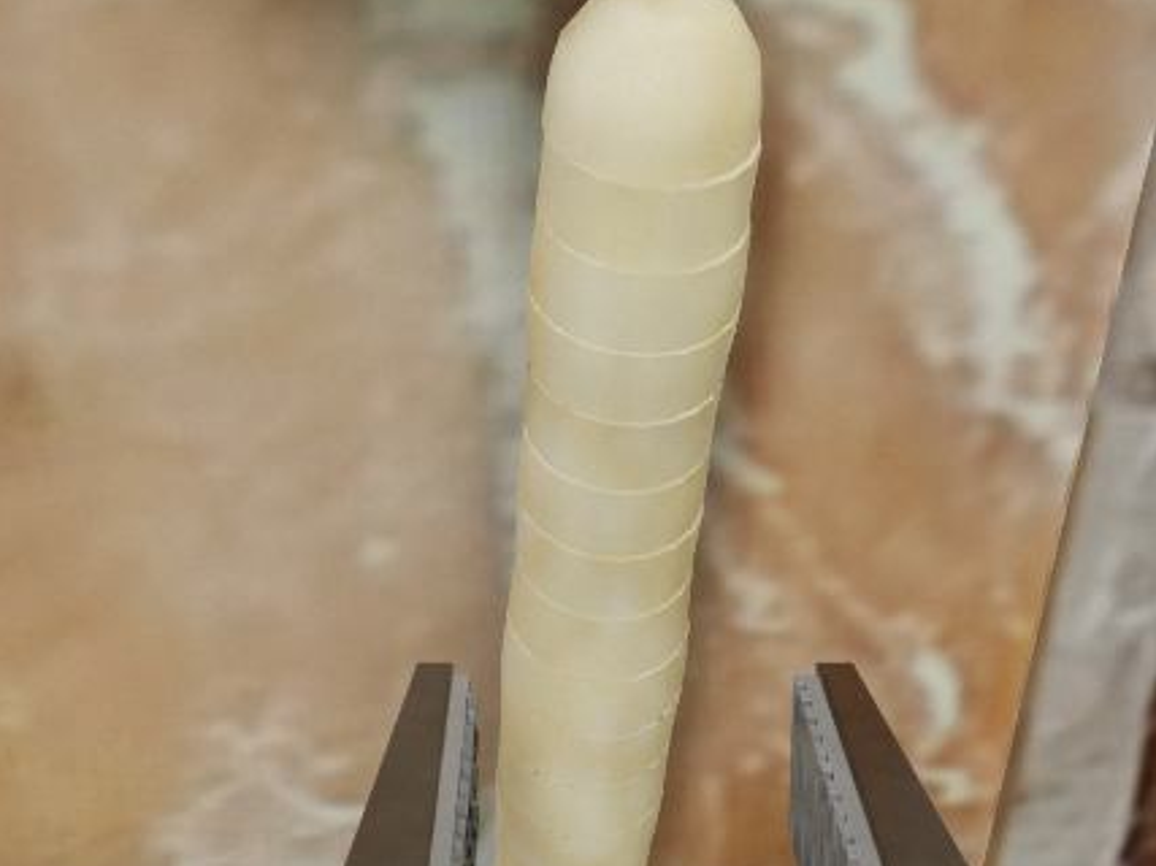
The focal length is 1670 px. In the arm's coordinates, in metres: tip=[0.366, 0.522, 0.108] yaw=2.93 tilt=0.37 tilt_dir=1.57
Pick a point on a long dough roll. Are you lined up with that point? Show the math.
Long dough roll: pixel (534, 686)
Going straight down, the gripper lands at: (622, 673)
Error right in the image ≈ -0.011 m
Error up in the image ≈ -0.004 m
Image right, in the arm's axes = (cos(yaw), sin(yaw)) = (cos(2.93), sin(2.93)) = (-0.978, 0.210)
Image up, in the arm's axes = (-sin(yaw), cos(yaw)) = (-0.210, -0.978)
Move = error right * image right + error up * image up = -0.011 * (-0.978, 0.210) + (-0.004) * (-0.210, -0.978) = (0.012, 0.002) m
Goal = tip + move = (0.366, 0.522) + (0.012, 0.002) = (0.378, 0.524) m
Distance to move = sqrt(0.012^2 + 0.002^2) = 0.012 m
Lined up (within 0.02 m)? 0.012 < 0.02, so yes
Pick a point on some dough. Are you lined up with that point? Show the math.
Dough: pixel (583, 821)
Going straight down, the gripper lands at: (622, 673)
Error right in the image ≈ -0.005 m
Error up in the image ≈ -0.029 m
Image right, in the arm's axes = (cos(yaw), sin(yaw)) = (cos(2.93), sin(2.93)) = (-0.978, 0.210)
Image up, in the arm's axes = (-sin(yaw), cos(yaw)) = (-0.210, -0.978)
Move = error right * image right + error up * image up = -0.005 * (-0.978, 0.210) + (-0.029) * (-0.210, -0.978) = (0.011, 0.027) m
Goal = tip + move = (0.366, 0.522) + (0.011, 0.027) = (0.377, 0.549) m
Distance to move = sqrt(0.011^2 + 0.027^2) = 0.029 m
Lined up (within 0.02 m)? 0.029 >= 0.02, so no
